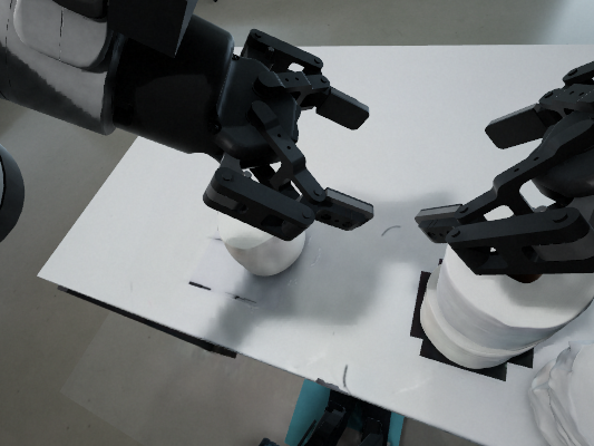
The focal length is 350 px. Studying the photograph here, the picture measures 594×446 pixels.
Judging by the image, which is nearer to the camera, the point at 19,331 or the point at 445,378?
the point at 445,378

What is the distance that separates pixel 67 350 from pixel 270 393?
92.8 cm

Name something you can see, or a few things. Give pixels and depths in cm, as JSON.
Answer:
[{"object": "white toilet paper roll", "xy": [429, 311], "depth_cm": 42.7}]

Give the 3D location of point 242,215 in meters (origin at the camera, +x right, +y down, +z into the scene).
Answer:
(-0.031, -0.004, 0.192)

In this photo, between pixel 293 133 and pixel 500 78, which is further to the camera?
pixel 500 78

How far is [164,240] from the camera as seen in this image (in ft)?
2.279

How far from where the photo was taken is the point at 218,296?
0.602 metres

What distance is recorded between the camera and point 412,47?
2.737 ft

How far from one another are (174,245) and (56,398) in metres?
1.183

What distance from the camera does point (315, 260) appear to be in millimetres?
597

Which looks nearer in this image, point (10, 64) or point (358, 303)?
point (10, 64)

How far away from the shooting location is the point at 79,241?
74.6 centimetres

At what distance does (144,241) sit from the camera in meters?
0.705

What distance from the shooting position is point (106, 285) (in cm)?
66.7

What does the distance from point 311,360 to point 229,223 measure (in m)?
0.244

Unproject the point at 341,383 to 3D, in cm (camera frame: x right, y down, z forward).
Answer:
(6.3, 22.6, 48.8)

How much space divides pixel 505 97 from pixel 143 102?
2.418 ft

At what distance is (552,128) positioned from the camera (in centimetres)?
18.8
